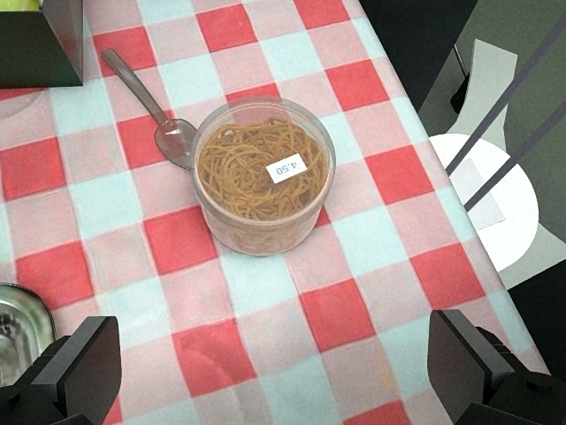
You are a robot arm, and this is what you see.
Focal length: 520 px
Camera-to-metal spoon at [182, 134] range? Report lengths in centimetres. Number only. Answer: 37.9
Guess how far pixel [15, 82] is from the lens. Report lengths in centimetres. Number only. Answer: 37.9
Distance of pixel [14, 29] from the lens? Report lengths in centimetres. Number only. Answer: 32.7
